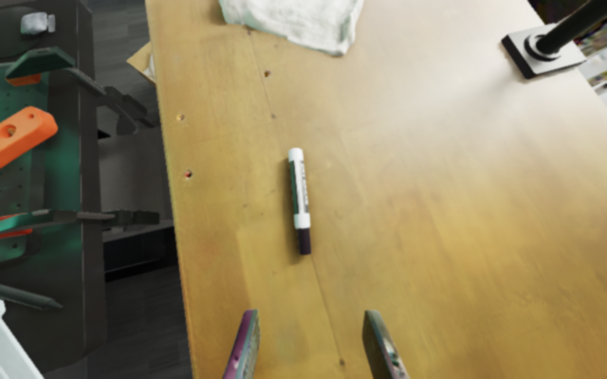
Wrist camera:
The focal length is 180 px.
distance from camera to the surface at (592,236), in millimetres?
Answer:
Approximately 206mm.
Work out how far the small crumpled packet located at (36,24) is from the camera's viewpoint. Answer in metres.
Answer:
I'd estimate 0.290m.
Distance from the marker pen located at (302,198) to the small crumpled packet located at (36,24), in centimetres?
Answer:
The distance is about 53.3cm.
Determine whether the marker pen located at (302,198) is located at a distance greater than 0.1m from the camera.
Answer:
yes
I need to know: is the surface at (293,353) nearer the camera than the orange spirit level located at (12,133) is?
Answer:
yes
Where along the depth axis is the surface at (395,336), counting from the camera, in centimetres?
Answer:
18.0cm, roughly.
